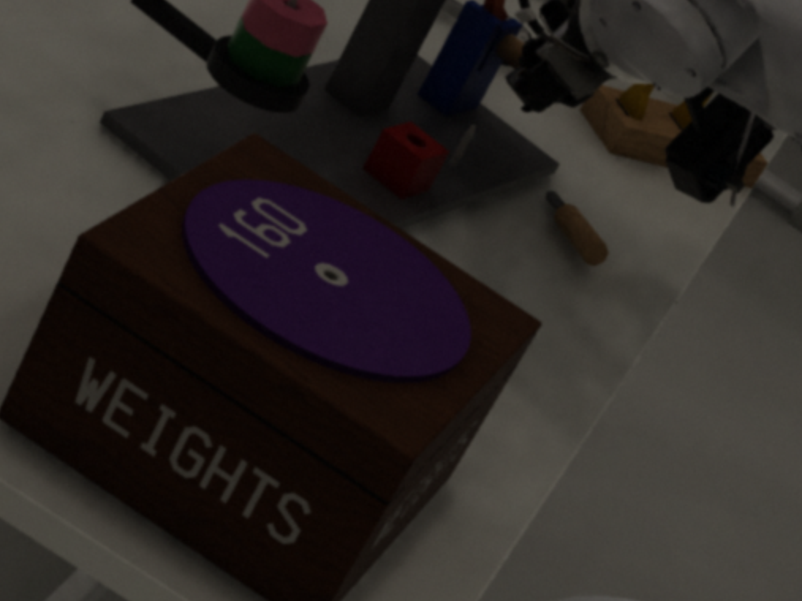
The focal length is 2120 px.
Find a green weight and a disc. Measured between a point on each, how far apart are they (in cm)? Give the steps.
Green weight: at (287, 67), depth: about 114.5 cm
Disc: at (401, 299), depth: about 96.8 cm
Gap across the image: about 15.3 cm
Depth gap = 114.5 - 96.8 = 17.7 cm
Total distance = sqrt(gap across the image^2 + depth gap^2) = sqrt(15.3^2 + 17.7^2) = 23.4 cm
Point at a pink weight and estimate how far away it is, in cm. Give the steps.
Pixel: (280, 30)
Edges: (248, 1), (321, 37)
Apparent size = sqrt((321 - 248)^2 + (37 - 1)^2) = 81 px
Real size: about 4.3 cm
Depth = focal length * real size / apparent size = 2120 * 4.3 / 81 = 112.5 cm
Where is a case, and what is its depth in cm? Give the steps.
Pixel: (247, 423)
Edges: (75, 242), (441, 486)
Apparent size = sqrt((441 - 75)^2 + (486 - 242)^2) = 440 px
Real size: about 20.4 cm
Depth = focal length * real size / apparent size = 2120 * 20.4 / 440 = 98.3 cm
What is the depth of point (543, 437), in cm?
115.7
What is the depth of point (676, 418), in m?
2.745
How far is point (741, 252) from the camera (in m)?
3.261
